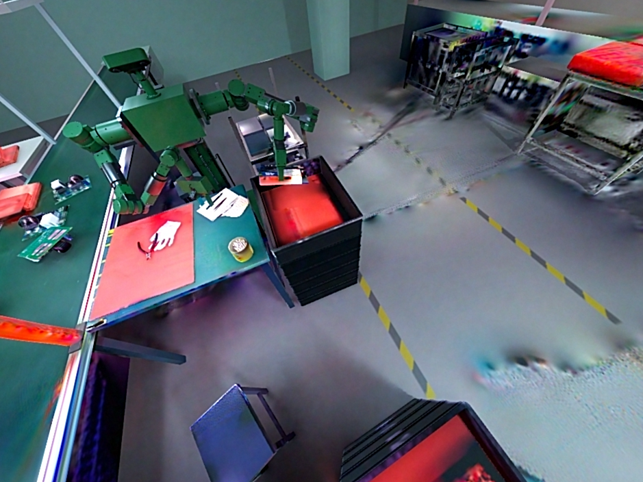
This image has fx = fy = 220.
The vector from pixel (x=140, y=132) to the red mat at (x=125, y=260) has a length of sixty-one centimetres.
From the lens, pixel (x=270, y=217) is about one hundred twenty centimetres away.
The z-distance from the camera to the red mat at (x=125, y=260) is one hundred four centimetres.
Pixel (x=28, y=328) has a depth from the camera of sixty-nine centimetres.
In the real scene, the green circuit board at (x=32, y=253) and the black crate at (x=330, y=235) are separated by one hundred forty-four centimetres, point to point.
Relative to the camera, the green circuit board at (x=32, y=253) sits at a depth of one hundred four centimetres.
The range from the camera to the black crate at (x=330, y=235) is one hundred two centimetres.
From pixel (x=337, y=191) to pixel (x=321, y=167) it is twenty-five centimetres.
